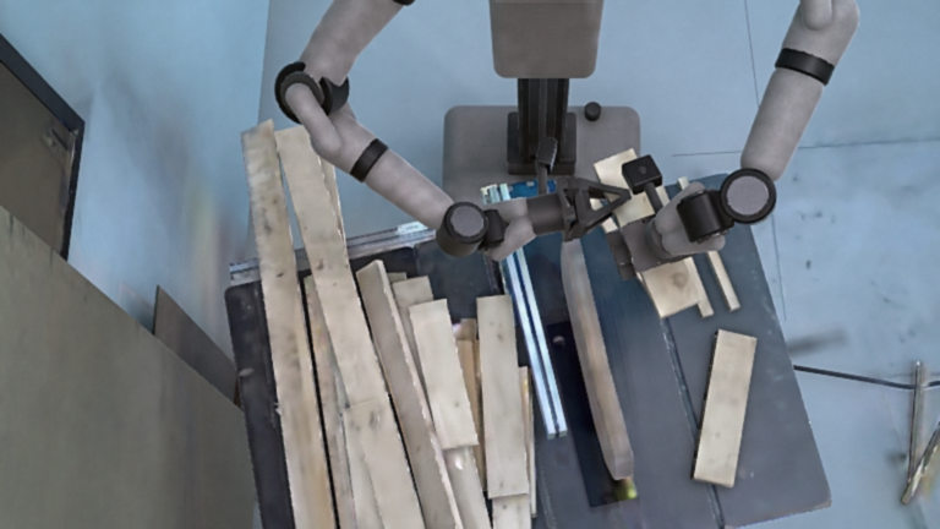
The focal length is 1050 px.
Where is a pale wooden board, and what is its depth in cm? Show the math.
Pixel: (730, 407)
Endpoints: (712, 483), (737, 333)
Size in pixels = √((737 − 712)² + (483 − 333)²) = 152 px
Actual size ≈ 24.4 cm
Depth = focal length × actual size ÷ size in pixels = 1050 × 24.4 ÷ 152 = 168.6 cm
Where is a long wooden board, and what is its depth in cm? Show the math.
Pixel: (298, 443)
Endpoints: (268, 329), (305, 323)
Size in pixels = √((305 − 268)² + (329 − 323)²) = 37 px
Actual size ≈ 6.3 cm
Depth = focal length × actual size ÷ size in pixels = 1050 × 6.3 ÷ 37 = 178.8 cm
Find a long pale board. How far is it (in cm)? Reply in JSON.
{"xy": [359, 419], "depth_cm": 166.0}
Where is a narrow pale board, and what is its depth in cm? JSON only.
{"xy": [372, 292], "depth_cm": 173.2}
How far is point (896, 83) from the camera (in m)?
2.687
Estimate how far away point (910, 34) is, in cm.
272.6
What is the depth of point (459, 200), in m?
2.440
